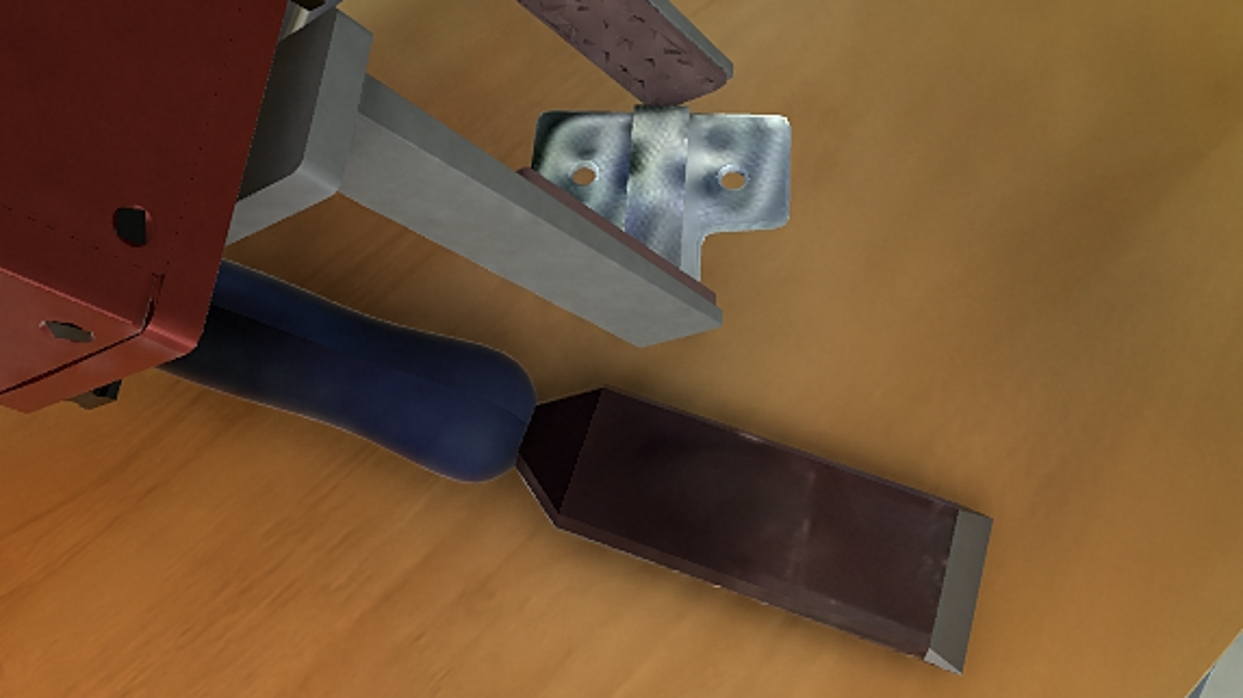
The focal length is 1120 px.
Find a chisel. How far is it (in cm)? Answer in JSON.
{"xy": [658, 512], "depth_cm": 26.5}
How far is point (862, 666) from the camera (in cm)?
25.9
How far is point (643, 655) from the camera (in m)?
0.26
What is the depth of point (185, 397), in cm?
30.4
